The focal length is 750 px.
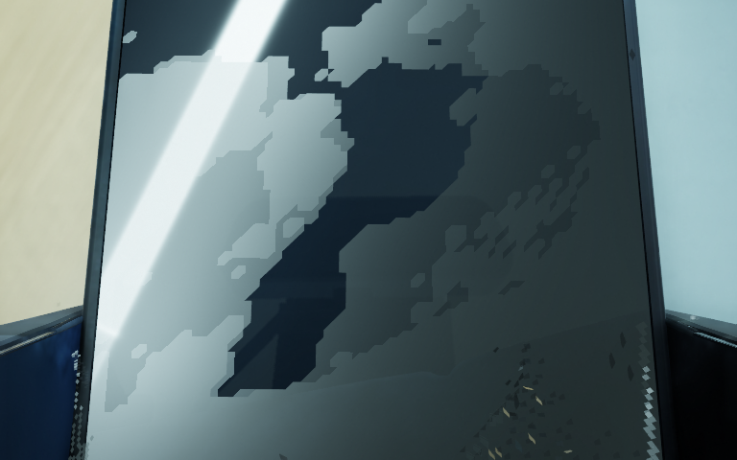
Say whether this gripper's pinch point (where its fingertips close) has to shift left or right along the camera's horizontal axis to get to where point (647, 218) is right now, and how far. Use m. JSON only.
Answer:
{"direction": "right", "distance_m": 0.039}

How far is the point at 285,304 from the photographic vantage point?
10.4cm

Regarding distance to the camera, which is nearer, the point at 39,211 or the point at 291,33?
the point at 291,33

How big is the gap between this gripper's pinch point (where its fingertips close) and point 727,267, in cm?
6.7

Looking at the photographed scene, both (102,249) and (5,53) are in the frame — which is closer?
(102,249)

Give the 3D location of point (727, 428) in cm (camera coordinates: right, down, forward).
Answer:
(4.2, 2.3, 8.7)

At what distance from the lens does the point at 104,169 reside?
0.355ft

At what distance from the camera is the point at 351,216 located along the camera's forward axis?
0.11 metres

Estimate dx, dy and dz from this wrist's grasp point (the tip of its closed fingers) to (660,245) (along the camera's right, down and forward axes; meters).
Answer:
(0.052, -0.015, 0.020)

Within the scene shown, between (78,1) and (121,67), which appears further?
(78,1)

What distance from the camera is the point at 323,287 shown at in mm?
105

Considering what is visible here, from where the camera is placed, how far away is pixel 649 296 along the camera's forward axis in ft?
0.34

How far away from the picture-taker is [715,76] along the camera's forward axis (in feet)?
0.48

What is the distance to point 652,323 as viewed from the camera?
104 millimetres

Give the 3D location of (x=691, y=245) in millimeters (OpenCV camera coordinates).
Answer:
(58, 3, 136)

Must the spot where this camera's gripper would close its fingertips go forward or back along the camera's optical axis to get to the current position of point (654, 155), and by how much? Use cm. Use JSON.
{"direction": "forward", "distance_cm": 2.6}

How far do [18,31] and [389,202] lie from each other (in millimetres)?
114

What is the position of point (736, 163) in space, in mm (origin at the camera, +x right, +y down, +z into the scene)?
(69, -12, 141)

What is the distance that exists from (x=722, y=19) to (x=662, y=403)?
0.290 feet

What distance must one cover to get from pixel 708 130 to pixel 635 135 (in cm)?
4.2

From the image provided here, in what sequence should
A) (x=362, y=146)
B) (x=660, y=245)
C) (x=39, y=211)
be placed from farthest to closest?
(x=39, y=211)
(x=660, y=245)
(x=362, y=146)

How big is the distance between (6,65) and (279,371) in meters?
0.11

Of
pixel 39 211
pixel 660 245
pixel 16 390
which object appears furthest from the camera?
pixel 39 211

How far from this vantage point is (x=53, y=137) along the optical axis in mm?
165

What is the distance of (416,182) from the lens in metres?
0.11

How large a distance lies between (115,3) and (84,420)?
6.2 centimetres

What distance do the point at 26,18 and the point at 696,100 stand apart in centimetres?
14.7
